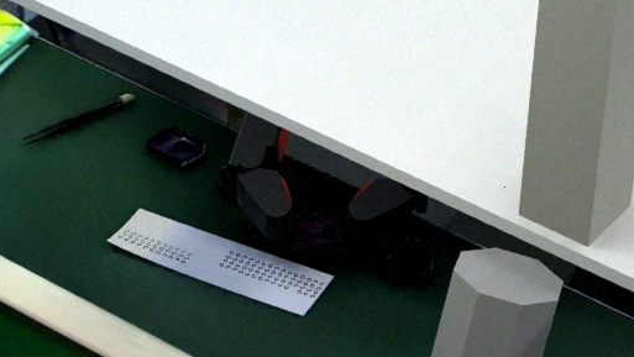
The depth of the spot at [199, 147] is 2.3 m.
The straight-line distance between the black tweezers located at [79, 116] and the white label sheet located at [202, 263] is 0.2 m.
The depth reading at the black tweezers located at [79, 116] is 2.3 m.
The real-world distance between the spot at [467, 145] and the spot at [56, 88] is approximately 1.2 m.
